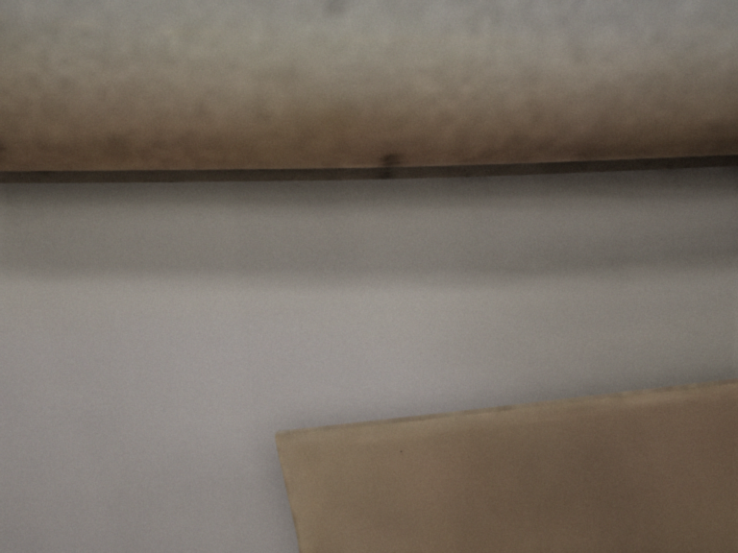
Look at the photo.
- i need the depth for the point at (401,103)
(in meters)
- 0.114 meters or so.
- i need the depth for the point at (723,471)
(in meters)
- Roughly 0.102 meters from the viewpoint.
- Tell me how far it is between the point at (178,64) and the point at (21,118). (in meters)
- Approximately 0.022 meters.
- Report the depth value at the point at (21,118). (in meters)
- That's 0.114 meters.
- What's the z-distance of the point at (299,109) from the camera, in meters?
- About 0.114 meters from the camera.
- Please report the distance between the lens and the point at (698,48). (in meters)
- About 0.114 meters.
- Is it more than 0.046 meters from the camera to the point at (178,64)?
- yes
